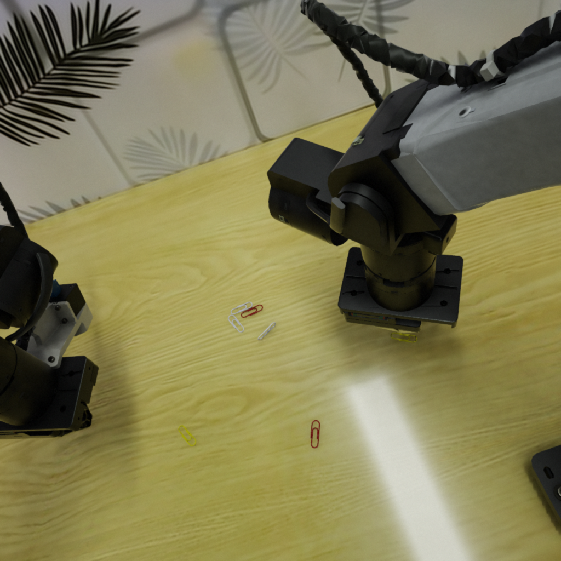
the spot at pixel (290, 468) depth value: 512 millimeters
depth reading for the spot at pixel (421, 237): 337 millimeters
lens-to-spot at pixel (195, 431) distance: 552 millimeters
